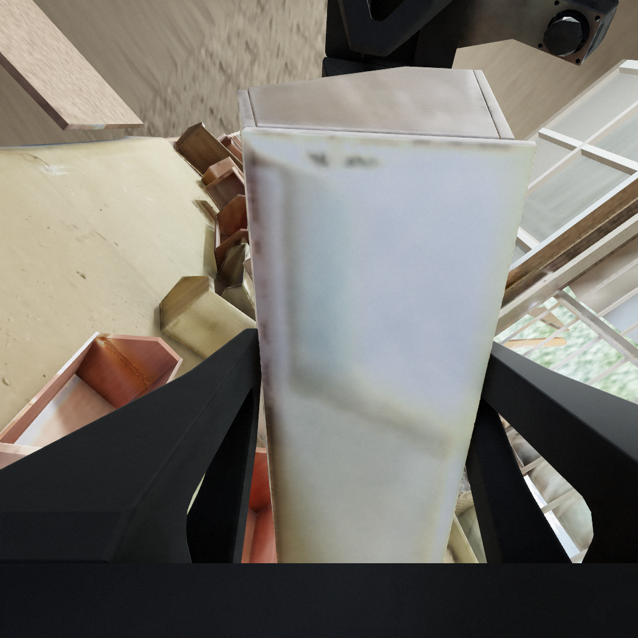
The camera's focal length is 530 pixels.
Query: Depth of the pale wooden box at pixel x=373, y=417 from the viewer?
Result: I'd estimate 11.0 centimetres.
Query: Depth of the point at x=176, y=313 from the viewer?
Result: I'd estimate 45.8 centimetres.
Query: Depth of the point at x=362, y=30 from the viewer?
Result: I'd estimate 20.6 centimetres.
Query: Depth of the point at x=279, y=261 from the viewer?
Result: I'd estimate 9.4 centimetres.
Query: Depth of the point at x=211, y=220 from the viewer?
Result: I'd estimate 76.5 centimetres.
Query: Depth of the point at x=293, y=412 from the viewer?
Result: I'd estimate 11.3 centimetres.
